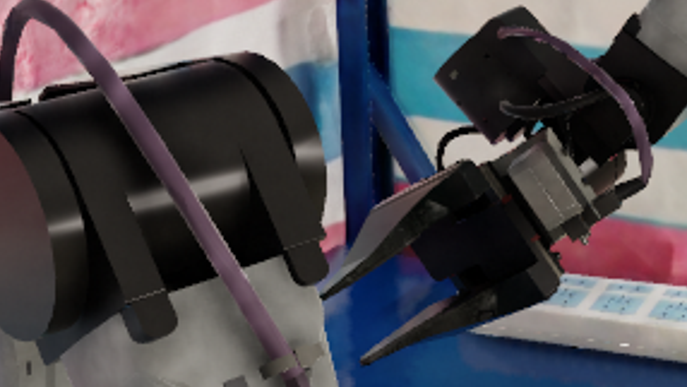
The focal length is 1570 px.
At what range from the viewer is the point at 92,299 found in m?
0.413

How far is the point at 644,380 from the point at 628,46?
274 mm

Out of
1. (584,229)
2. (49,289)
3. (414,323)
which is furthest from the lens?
(414,323)

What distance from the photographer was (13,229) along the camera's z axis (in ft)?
1.353

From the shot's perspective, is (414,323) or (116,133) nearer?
(116,133)

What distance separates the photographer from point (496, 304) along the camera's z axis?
928 mm

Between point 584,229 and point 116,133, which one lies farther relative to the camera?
point 584,229

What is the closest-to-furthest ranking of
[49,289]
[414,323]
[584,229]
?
[49,289] < [584,229] < [414,323]

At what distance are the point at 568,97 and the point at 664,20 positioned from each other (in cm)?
8.2

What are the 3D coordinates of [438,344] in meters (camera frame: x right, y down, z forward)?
(0.070, 0.112, 1.169)

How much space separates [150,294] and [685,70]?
58.2 cm

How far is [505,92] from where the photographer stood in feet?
3.253

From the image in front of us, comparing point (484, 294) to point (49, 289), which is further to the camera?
point (484, 294)

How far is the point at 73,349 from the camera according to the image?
1.407 feet

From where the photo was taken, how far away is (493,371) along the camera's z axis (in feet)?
3.679

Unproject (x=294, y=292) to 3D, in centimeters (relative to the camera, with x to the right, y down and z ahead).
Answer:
(-1.4, 2.7, 43.0)

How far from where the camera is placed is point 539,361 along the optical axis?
113.3 centimetres

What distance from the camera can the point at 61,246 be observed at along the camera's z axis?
398mm

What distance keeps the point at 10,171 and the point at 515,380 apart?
74.3cm

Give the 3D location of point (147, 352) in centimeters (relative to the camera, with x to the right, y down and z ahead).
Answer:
(-5.1, 4.1, 40.4)

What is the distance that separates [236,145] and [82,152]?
4.6cm

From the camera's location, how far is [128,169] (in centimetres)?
41.2

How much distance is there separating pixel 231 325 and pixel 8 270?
2.48 inches
